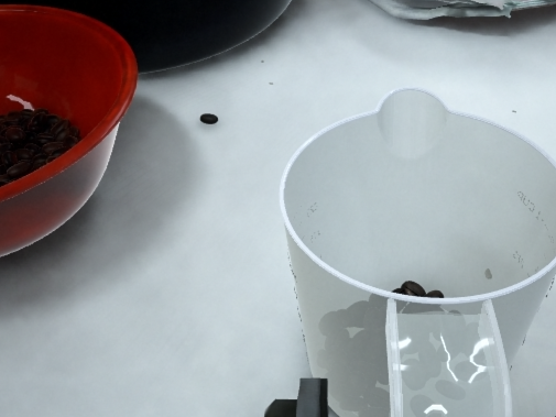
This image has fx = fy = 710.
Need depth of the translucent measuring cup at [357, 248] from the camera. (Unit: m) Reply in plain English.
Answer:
Maybe 0.260 m.
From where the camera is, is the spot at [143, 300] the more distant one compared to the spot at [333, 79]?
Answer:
No.
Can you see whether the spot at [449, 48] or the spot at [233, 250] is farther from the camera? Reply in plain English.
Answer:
Probably the spot at [449, 48].
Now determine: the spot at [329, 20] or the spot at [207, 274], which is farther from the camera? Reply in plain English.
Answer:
The spot at [329, 20] is more distant.
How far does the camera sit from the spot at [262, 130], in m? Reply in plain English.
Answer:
Approximately 0.368 m.
